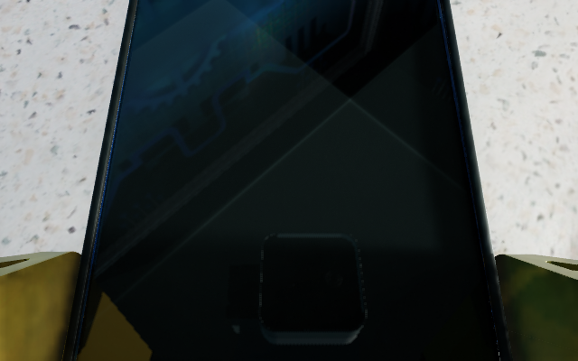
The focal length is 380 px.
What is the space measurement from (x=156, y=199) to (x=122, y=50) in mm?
35

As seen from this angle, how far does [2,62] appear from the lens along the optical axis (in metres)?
0.135

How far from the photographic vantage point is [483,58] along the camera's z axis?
0.140m

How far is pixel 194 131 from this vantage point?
0.076 metres

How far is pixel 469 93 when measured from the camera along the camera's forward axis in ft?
0.446

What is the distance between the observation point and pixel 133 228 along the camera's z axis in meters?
0.069

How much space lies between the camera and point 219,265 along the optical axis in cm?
6.7

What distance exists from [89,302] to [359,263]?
0.047 m

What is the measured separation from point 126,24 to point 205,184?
0.043m

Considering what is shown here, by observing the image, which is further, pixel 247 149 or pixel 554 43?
pixel 554 43

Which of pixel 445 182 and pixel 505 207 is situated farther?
pixel 505 207

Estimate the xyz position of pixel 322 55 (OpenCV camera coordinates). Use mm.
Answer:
(7, -27, 82)

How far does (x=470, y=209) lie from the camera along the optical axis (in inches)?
2.76

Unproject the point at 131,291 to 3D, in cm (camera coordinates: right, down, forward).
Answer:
(-2.7, 1.9, 6.5)

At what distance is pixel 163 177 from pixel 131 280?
0.020 m

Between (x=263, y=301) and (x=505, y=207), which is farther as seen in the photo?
(x=505, y=207)

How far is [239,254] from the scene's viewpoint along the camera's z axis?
0.067m
